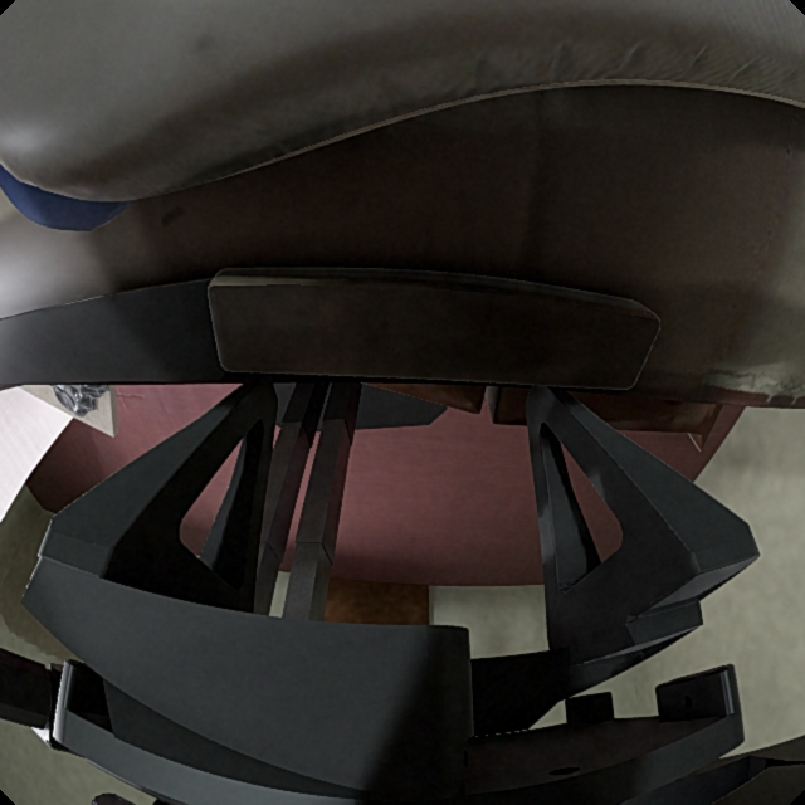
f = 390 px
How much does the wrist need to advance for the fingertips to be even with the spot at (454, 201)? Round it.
around 1 centimeter
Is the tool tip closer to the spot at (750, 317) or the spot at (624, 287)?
the spot at (624, 287)
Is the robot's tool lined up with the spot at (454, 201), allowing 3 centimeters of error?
no
